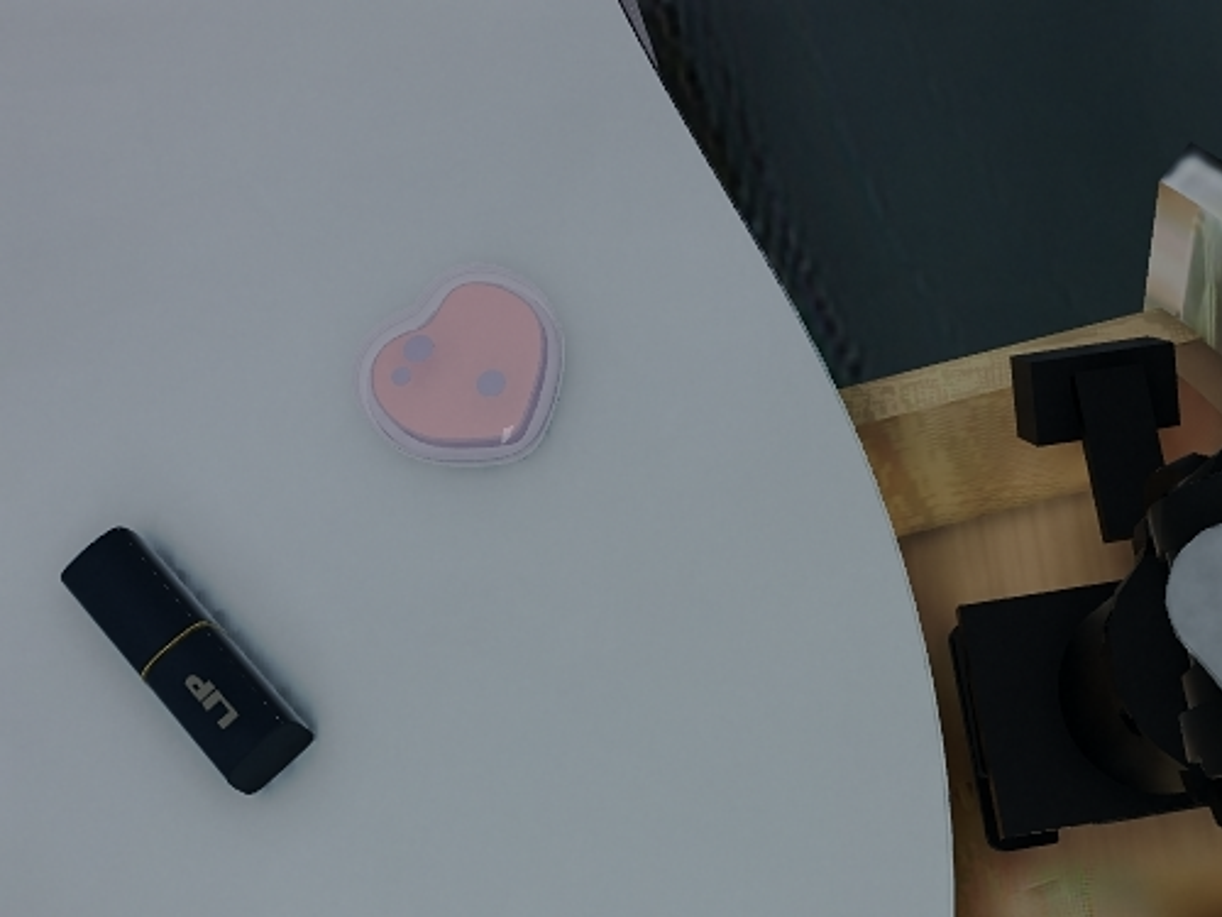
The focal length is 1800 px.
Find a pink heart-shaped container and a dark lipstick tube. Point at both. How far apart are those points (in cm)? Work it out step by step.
Pink heart-shaped container: pixel (438, 382), depth ≈ 44.9 cm
Dark lipstick tube: pixel (133, 619), depth ≈ 43.3 cm
Offset across the image ≈ 9.2 cm
Depth offset = 44.9 − 43.3 = 1.6 cm
Total distance = √(offset across the image² + depth offset²) = √(9.2² + 1.6²) = 9.3 cm
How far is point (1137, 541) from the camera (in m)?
0.443
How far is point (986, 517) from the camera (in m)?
0.691
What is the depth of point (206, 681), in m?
0.424
